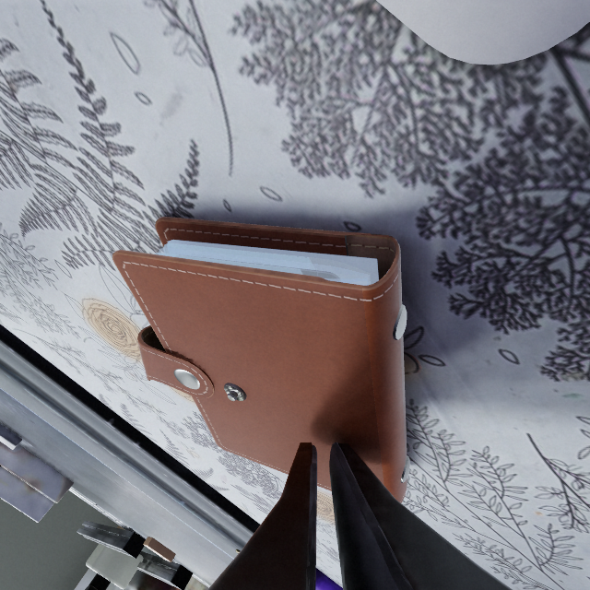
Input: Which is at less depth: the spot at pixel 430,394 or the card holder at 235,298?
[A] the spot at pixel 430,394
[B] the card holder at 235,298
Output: B
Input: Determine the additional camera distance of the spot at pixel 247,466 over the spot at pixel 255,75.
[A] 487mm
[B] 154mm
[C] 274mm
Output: B
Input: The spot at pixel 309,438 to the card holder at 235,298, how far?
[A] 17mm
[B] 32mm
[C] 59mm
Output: C
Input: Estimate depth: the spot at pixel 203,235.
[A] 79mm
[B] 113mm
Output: B
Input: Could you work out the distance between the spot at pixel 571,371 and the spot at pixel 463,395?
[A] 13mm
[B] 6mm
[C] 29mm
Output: C
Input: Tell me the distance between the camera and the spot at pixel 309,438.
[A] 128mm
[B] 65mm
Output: A
